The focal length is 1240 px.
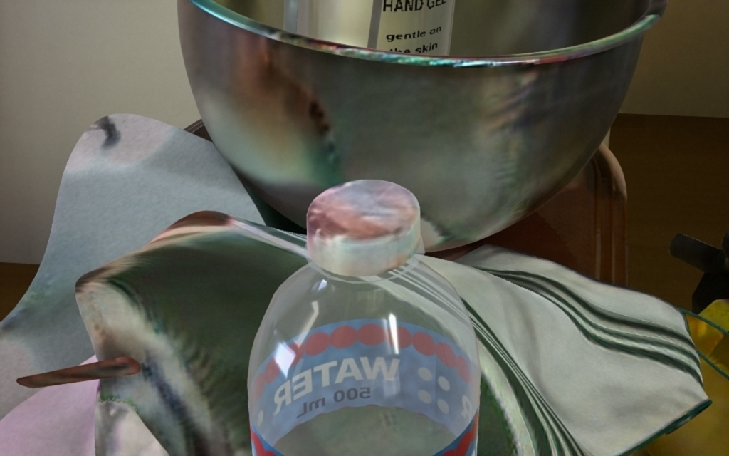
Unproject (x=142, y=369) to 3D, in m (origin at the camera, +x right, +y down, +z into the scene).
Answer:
(-0.075, 0.048, 0.417)

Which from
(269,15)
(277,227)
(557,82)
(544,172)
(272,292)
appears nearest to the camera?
(272,292)

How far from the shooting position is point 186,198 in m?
0.611

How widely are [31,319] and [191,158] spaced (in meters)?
0.117

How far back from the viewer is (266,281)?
459 millimetres

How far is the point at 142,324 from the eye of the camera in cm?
42.6

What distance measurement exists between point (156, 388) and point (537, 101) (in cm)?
22.2

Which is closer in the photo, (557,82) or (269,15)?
(557,82)

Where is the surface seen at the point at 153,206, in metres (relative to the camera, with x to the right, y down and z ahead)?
(-0.104, -0.011, 0.612)

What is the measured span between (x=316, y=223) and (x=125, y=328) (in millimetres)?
138

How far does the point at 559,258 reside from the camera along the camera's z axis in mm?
648

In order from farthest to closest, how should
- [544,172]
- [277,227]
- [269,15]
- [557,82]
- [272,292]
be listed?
[269,15] > [277,227] > [544,172] > [557,82] > [272,292]

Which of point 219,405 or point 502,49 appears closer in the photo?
point 219,405

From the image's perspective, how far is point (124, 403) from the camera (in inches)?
16.24

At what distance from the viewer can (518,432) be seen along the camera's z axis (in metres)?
0.455

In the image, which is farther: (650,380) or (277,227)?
(277,227)

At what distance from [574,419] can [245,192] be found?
19.1 cm

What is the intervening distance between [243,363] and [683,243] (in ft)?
1.662

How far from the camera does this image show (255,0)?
0.711 meters

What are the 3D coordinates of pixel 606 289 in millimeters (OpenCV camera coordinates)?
(121, 31, 621)

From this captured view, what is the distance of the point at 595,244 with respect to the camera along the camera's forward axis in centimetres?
66.0

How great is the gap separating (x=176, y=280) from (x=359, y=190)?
0.480 ft

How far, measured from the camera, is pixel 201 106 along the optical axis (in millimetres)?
607
